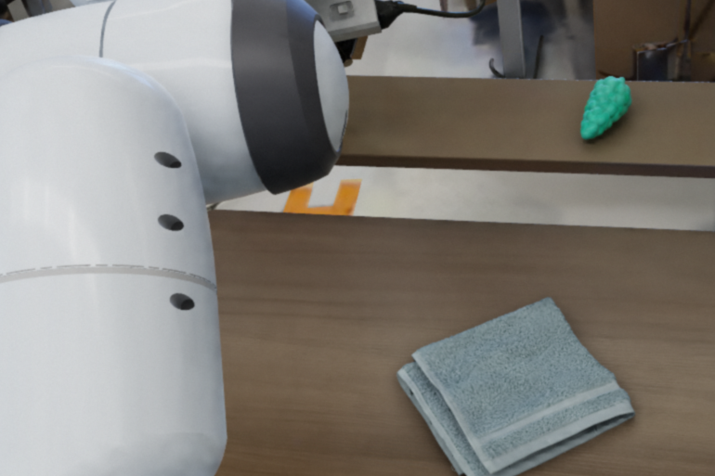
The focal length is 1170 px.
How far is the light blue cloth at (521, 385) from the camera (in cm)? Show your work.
True span: about 17.6 cm
Edges: (430, 430), (589, 352)
Apparent span = sqrt((589 - 430)^2 + (430 - 352)^2) = 177 px
Depth = focal length * true span / apparent span = 1170 * 17.6 / 177 = 116.3 cm
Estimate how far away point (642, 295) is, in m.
1.222
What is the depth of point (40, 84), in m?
0.491
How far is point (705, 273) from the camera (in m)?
1.236
